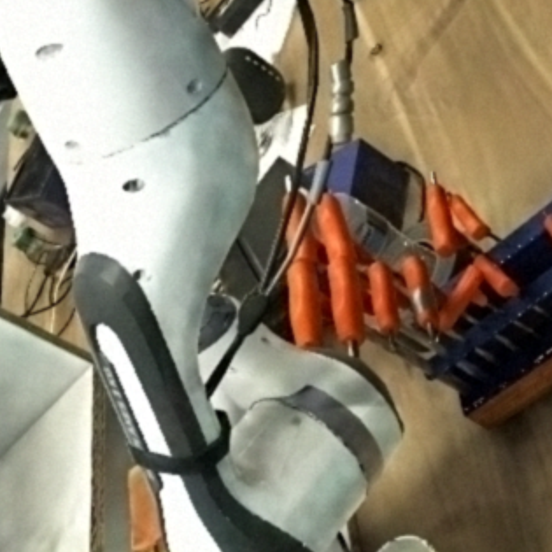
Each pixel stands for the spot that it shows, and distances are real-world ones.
The distance from the spot at pixel 274,318 to the spot at pixel 540,293 is 0.37 metres.
Of the spot at pixel 409,63 and the spot at pixel 186,444, the more remote from the camera is the spot at pixel 409,63.
From where the picture was taken, the spot at pixel 274,318 is about 1.26 metres away.
Seen from the camera, the spot at pixel 195,514 lies at a depth of 0.68 metres.
The spot at pixel 409,63 lies at a distance from the spot at pixel 261,28 of about 0.47 metres.
From the viewpoint of this photo, the spot at pixel 540,293 is 0.96 metres away.
Straight-line distance, the spot at pixel 195,514 to the spot at pixel 375,461: 0.13 metres.
